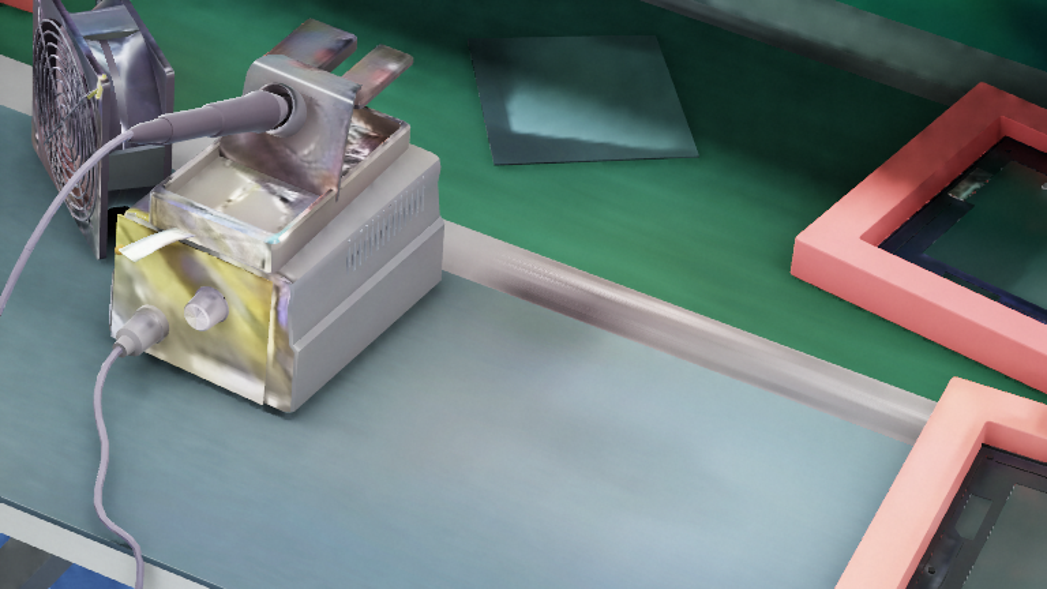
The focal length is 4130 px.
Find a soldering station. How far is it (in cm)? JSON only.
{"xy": [270, 315], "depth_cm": 217.3}
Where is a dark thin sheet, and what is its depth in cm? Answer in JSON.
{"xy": [600, 86], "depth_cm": 249.2}
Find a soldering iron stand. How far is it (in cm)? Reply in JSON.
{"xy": [278, 176], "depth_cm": 220.8}
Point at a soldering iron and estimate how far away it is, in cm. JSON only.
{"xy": [214, 117], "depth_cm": 211.9}
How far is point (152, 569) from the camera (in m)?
2.11
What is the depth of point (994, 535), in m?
2.15
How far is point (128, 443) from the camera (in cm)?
217.7
